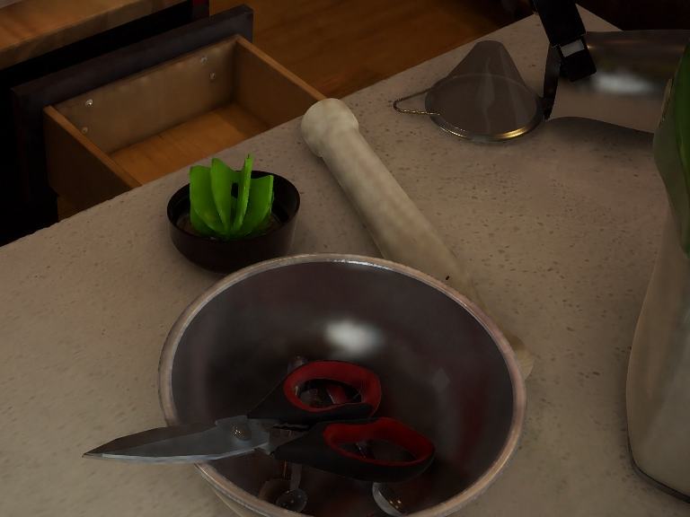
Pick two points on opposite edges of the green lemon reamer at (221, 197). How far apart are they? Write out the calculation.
Physical span ≈ 5.6 cm
Opposite edges: (189, 199), (273, 195)
Span in the image = √((273 − 189)² + (199 − 195)²) = 84 px
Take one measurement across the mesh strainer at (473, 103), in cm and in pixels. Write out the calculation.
Physical span ≈ 6.9 cm
Opposite edges: (451, 71), (500, 141)
Span in the image = √((500 − 451)² + (141 − 71)²) = 85 px
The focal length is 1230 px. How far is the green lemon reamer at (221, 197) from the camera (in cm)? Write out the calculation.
Depth = focal length × physical span ÷ span in the image = 1230 × 5.6 ÷ 84 = 82.0 cm
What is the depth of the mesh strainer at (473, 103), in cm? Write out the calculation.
Depth = focal length × physical span ÷ span in the image = 1230 × 6.9 ÷ 85 = 99.8 cm
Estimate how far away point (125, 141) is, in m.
1.408
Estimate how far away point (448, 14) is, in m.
2.870
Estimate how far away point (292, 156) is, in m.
0.927
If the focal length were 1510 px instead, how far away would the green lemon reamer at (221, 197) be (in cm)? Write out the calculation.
Depth = focal length × physical span ÷ span in the image = 1510 × 5.6 ÷ 84 = 100.7 cm
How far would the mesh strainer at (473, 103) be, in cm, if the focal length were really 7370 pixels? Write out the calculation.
Depth = focal length × physical span ÷ span in the image = 7370 × 6.9 ÷ 85 = 598.3 cm
